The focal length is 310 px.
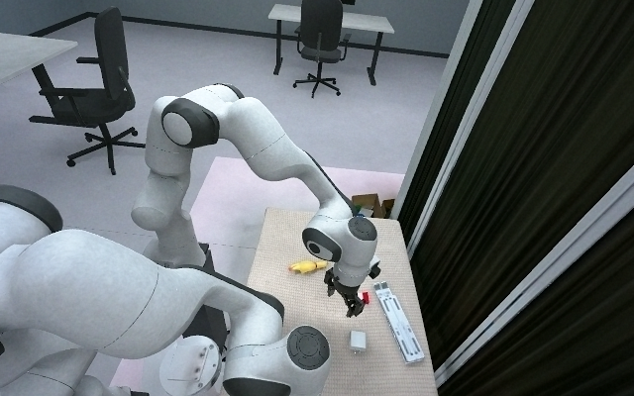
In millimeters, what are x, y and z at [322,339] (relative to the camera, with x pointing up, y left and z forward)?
(-231, -9, 505)

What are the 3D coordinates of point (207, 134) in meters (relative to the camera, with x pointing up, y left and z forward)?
(0.129, 0.221, 0.624)

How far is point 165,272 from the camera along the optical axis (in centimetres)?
39.0

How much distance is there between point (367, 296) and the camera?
1072mm

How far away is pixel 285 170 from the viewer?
2.206 feet

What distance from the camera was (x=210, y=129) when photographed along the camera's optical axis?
624mm

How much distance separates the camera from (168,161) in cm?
75.8

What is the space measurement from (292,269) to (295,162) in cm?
55.1

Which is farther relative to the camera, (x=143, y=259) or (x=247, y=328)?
(x=247, y=328)

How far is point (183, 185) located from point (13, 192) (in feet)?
1.79

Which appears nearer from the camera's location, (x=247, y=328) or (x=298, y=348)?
(x=298, y=348)

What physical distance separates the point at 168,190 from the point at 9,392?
0.49 m

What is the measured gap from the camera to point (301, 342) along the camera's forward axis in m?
0.49

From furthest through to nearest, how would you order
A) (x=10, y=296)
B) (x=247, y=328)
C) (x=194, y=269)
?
(x=247, y=328), (x=194, y=269), (x=10, y=296)

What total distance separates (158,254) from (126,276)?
29.94 inches

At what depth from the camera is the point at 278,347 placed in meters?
0.49

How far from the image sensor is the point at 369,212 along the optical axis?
7.278 ft

